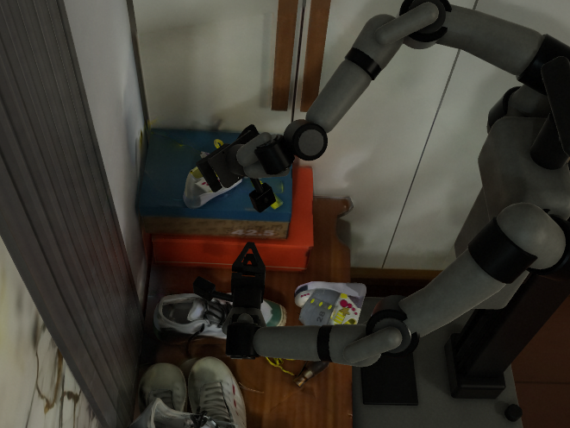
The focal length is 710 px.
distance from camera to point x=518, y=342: 1.69 meters
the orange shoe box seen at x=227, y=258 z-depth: 1.69 meters
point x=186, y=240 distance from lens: 1.62 meters
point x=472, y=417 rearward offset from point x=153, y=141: 0.29 meters
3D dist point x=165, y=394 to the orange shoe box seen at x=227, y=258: 0.36 meters
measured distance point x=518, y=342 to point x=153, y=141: 0.97 meters
